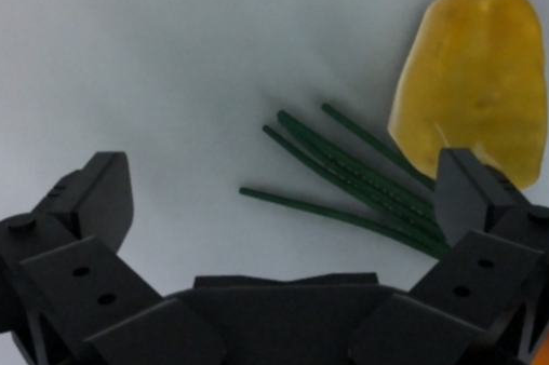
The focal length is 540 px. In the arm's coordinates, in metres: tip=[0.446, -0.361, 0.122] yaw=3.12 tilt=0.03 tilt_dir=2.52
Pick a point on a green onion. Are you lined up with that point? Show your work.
Green onion: pixel (291, 124)
Spot straight below the gripper: (277, 63)
Gap right in the picture ≈ 0.006 m
Gap up in the picture ≈ -0.029 m
Picture right, in the arm's axes = (cos(yaw), sin(yaw)) = (cos(3.12), sin(3.12)) = (-1.000, 0.022)
Picture up, in the arm's axes = (-sin(yaw), cos(yaw)) = (-0.022, -1.000)
Move = gap right * picture right + gap up * picture up = 0.006 * (-1.000, 0.022) + (-0.029) * (-0.022, -1.000) = (-0.005, 0.029) m
New position = tip + move = (0.446, -0.361) + (-0.005, 0.029) = (0.441, -0.332) m
Length of the move = sqrt((-0.005)^2 + 0.029^2) = 0.029 m
Lined up (within 0.02 m)? 0.029 >= 0.02, so no
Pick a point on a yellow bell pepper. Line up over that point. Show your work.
Yellow bell pepper: pixel (487, 49)
Spot straight below the gripper: (277, 63)
Gap right in the picture ≈ 0.089 m
Gap up in the picture ≈ 0.018 m
Picture right, in the arm's axes = (cos(yaw), sin(yaw)) = (cos(3.12), sin(3.12)) = (-1.000, 0.022)
Picture up, in the arm's axes = (-sin(yaw), cos(yaw)) = (-0.022, -1.000)
Move = gap right * picture right + gap up * picture up = 0.089 * (-1.000, 0.022) + 0.018 * (-0.022, -1.000) = (-0.089, -0.016) m
New position = tip + move = (0.446, -0.361) + (-0.089, -0.016) = (0.357, -0.377) m
Length of the move = sqrt((-0.089)^2 + (-0.016)^2) = 0.090 m
Already lined up (within 0.02 m)? 0.090 >= 0.02, so no
